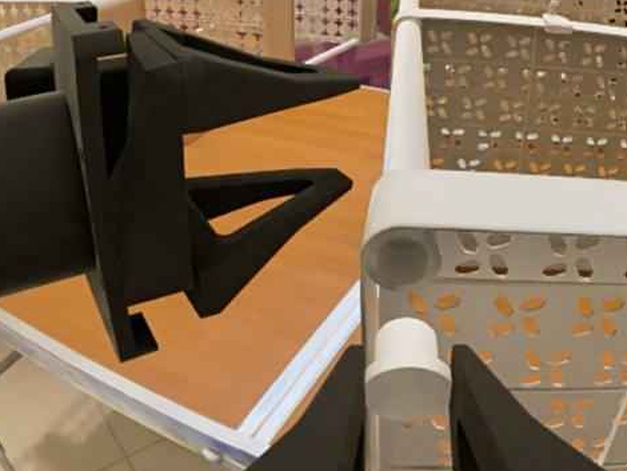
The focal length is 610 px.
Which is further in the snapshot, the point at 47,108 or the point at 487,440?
the point at 47,108

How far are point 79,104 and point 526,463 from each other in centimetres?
12.7

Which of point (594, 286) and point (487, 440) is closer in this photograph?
point (487, 440)

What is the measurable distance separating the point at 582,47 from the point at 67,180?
35.9 centimetres

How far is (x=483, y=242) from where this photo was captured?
174 millimetres

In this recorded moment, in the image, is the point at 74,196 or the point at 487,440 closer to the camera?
the point at 487,440

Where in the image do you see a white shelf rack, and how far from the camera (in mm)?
(278,11), 779 mm

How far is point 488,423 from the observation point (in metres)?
0.08

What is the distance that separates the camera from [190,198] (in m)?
0.22

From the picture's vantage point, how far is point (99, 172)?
15.2cm

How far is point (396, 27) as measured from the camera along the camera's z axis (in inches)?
14.48

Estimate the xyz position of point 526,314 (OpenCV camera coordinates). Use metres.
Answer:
(0.068, 0.026, 0.186)

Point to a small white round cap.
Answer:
(406, 396)

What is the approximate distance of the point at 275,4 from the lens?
77.0 cm

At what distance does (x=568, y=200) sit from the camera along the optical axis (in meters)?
0.15

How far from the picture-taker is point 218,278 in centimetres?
18.7

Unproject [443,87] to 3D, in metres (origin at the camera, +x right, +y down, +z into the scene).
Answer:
(0.090, -0.106, 0.415)

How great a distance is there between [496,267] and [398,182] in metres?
0.32

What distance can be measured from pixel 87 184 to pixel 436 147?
329 mm
